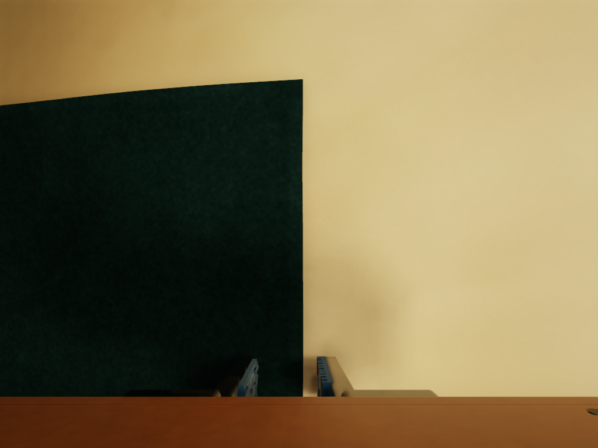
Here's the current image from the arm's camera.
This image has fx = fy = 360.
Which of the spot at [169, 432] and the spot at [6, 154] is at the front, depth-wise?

The spot at [169, 432].

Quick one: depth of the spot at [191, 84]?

0.195 meters.

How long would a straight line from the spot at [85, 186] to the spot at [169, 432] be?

0.186 meters.

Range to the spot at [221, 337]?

0.187 meters.

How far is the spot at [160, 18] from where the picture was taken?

0.200 meters.

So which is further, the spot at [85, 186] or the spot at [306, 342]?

The spot at [85, 186].

